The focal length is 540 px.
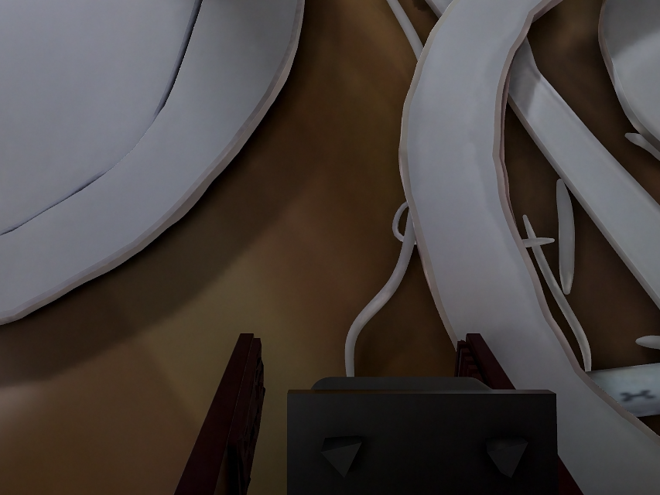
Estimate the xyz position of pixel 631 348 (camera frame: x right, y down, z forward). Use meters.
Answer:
(0.113, 0.038, 0.202)

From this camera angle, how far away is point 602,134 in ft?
0.696

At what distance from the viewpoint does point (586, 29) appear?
218 mm

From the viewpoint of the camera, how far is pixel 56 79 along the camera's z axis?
0.682 ft

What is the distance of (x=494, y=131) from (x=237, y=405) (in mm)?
126

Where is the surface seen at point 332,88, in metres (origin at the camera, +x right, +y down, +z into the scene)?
(0.001, -0.063, 0.214)

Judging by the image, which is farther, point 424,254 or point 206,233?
point 206,233

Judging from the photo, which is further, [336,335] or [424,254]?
[336,335]

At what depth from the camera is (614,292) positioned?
0.204 meters

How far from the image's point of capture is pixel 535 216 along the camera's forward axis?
0.682 feet

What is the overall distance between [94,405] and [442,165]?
6.05 inches

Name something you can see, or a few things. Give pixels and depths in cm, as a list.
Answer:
- thin pale shaving (567,280): 19.7 cm
- white disc (15,285): 19.4 cm

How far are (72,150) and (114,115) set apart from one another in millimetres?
21

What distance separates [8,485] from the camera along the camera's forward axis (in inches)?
7.62

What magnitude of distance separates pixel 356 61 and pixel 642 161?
0.392 feet

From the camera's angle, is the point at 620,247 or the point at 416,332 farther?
the point at 416,332

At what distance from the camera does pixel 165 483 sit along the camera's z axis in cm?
19.4

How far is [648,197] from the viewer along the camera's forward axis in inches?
7.18
